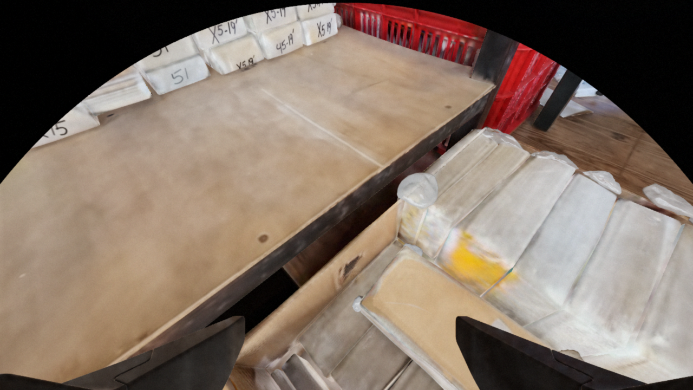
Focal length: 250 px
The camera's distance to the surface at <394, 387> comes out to 10 inches.
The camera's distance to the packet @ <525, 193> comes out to 12 inches.
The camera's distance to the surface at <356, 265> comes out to 12 inches.
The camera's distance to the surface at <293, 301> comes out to 9 inches.
